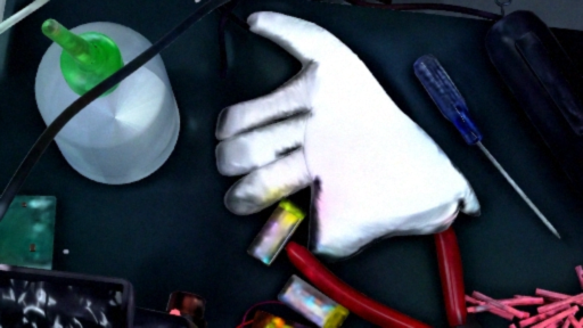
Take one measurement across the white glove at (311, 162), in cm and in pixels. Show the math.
True size ≈ 9.2 cm
Edges: (258, 211), (388, 94)
Apparent size = √((388 - 258)² + (211 - 94)²) = 175 px
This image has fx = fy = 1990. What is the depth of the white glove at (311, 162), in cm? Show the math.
Distance = focal length × true size / apparent size = 1990 × 9.2 / 175 = 104.6 cm
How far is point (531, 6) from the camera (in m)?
1.86
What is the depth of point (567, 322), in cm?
102.0
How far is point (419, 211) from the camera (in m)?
1.03
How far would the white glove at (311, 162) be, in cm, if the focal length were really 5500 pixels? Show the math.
Distance = focal length × true size / apparent size = 5500 × 9.2 / 175 = 289.1 cm
